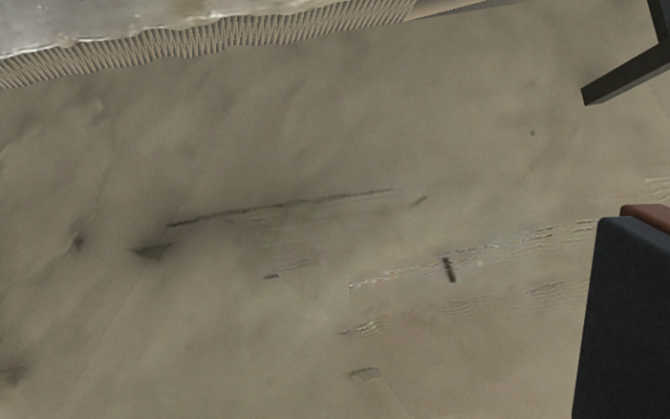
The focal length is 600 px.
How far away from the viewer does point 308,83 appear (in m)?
1.284

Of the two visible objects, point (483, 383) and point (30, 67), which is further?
point (483, 383)

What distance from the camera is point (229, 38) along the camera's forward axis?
13.16 inches

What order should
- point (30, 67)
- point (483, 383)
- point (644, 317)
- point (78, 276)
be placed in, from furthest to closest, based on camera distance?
point (483, 383) → point (78, 276) → point (30, 67) → point (644, 317)

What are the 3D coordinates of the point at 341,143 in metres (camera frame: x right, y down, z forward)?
(0.010, -0.141, 1.279)

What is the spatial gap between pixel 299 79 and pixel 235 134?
181 millimetres

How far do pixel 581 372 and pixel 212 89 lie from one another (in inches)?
49.12

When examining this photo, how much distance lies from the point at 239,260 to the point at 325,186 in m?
0.235

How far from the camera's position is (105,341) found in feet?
3.834

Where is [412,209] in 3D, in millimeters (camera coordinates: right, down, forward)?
(154, 0, 1283)

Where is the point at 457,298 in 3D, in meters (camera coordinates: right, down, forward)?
(0.241, 0.179, 1.275)

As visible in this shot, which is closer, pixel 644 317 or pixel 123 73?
pixel 644 317

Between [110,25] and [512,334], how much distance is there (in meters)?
1.142

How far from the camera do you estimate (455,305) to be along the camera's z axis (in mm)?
1273

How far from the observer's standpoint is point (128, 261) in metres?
1.192

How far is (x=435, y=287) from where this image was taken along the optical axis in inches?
50.06

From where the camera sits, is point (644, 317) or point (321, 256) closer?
point (644, 317)

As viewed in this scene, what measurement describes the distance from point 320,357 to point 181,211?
0.407 meters

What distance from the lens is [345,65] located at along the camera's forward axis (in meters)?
1.299

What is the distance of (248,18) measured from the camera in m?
0.310

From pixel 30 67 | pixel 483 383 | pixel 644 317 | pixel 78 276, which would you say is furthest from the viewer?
pixel 483 383

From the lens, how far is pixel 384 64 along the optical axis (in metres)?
1.311

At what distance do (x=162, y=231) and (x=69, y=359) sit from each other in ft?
1.022
